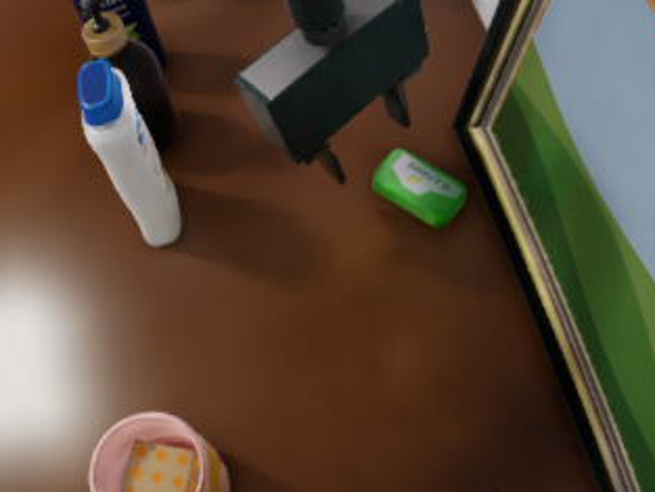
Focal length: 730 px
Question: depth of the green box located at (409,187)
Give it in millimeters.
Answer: 706

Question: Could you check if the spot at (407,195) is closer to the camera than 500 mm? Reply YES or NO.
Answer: NO

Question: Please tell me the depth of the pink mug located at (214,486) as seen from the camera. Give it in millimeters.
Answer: 541

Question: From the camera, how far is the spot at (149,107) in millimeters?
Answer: 702

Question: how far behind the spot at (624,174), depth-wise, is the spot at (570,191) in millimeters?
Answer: 79

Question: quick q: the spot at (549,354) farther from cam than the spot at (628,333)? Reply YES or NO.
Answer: YES

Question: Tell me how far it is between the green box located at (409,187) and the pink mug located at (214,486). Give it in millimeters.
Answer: 338

